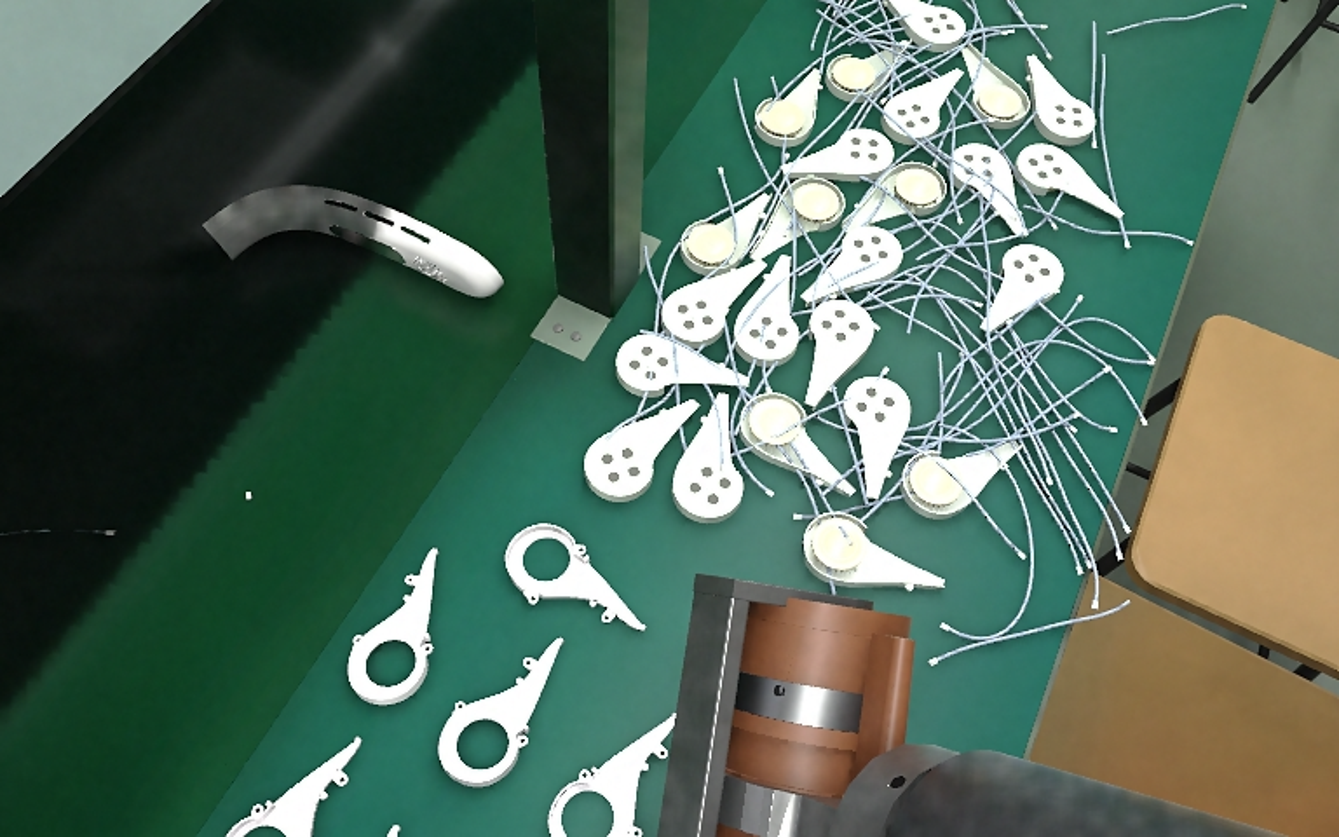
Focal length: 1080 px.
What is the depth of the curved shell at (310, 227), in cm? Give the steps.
Actual size ≈ 18.6 cm
Opposite edges: (216, 213), (477, 253)
Size in the image = √((477 - 216)² + (253 - 213)²) = 264 px
Distance from the camera = focal length × actual size / size in the image = 1080 × 18.6 / 264 = 76.1 cm
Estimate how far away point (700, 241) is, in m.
0.773
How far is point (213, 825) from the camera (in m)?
0.582
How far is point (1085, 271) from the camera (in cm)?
78.9
